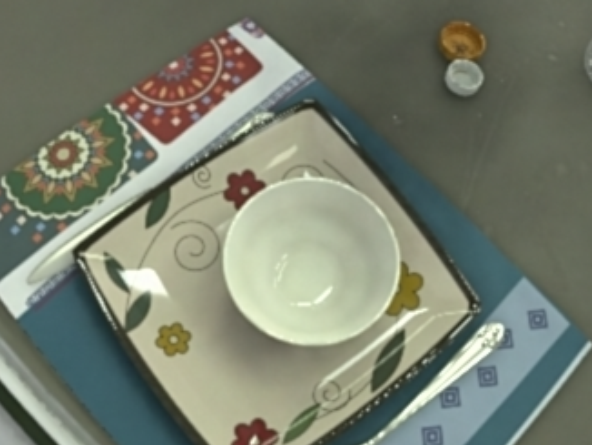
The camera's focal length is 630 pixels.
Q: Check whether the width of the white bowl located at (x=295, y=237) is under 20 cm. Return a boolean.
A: true
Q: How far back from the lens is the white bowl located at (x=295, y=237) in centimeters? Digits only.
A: 43.4
